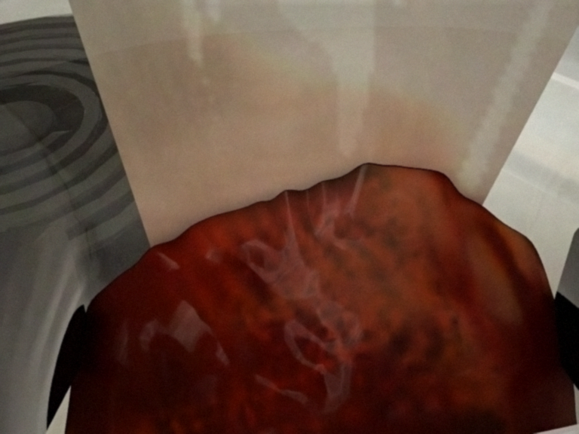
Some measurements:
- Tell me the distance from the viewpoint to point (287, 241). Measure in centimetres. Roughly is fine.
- I'd say 7 centimetres.
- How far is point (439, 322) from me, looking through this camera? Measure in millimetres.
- I'd say 64 millimetres.
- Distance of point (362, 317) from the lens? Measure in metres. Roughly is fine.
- Close to 0.06 metres.
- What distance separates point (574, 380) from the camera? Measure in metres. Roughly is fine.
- I'd estimate 0.06 metres.
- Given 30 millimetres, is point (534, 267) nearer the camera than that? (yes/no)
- No.
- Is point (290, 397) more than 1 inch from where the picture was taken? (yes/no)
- Yes.
